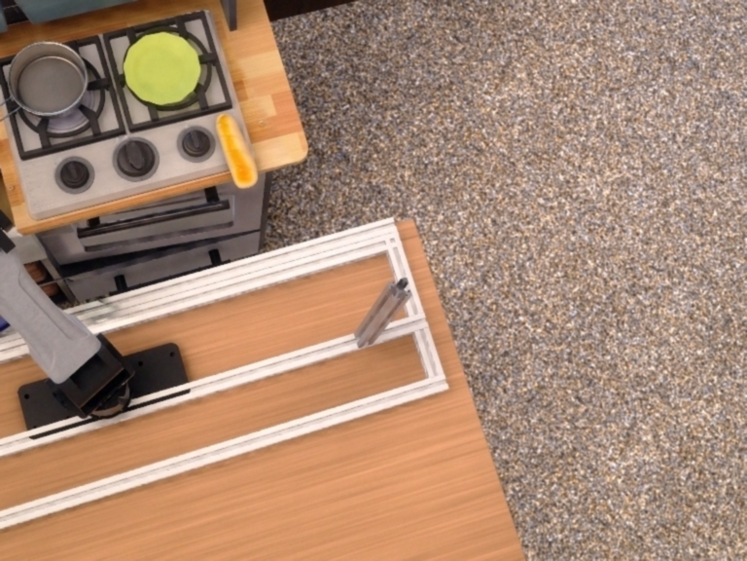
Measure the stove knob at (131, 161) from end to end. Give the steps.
True span ≈ 4.7 cm
Endpoints: (122, 171), (148, 145)
Span in the image = √((148 − 122)² + (171 − 145)²) = 37 px
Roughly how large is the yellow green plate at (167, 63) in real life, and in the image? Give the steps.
True span ≈ 9.4 cm
Endpoints: (125, 75), (198, 61)
Span in the image = √((198 − 125)² + (75 − 61)²) = 74 px
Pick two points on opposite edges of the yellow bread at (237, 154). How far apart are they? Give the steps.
True span ≈ 10.0 cm
Endpoints: (222, 114), (250, 186)
Span in the image = √((250 − 222)² + (186 − 114)²) = 77 px
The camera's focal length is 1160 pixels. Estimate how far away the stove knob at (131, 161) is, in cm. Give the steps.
Depth = focal length × true span / span in the image = 1160 × 4.7 / 37 = 147.4 cm
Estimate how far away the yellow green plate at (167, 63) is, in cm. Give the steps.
Depth = focal length × true span / span in the image = 1160 × 9.4 / 74 = 147.4 cm
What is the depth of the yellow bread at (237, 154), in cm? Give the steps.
Depth = focal length × true span / span in the image = 1160 × 10.0 / 77 = 150.6 cm
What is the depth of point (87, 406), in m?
1.340
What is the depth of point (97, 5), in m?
1.466
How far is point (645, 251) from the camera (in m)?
2.121
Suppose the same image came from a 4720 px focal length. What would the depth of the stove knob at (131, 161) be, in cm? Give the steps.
Depth = focal length × true span / span in the image = 4720 × 4.7 / 37 = 599.6 cm
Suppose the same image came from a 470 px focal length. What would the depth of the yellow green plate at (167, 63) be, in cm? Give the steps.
Depth = focal length × true span / span in the image = 470 × 9.4 / 74 = 59.7 cm
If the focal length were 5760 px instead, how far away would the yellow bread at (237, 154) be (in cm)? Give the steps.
Depth = focal length × true span / span in the image = 5760 × 10.0 / 77 = 748.1 cm
